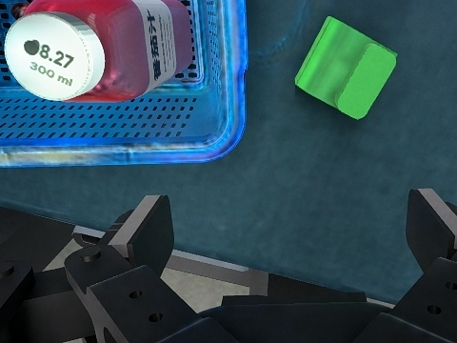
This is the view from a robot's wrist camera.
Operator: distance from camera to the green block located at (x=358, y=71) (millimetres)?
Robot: About 325 mm.
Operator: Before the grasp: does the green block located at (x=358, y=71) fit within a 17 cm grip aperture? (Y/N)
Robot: Y
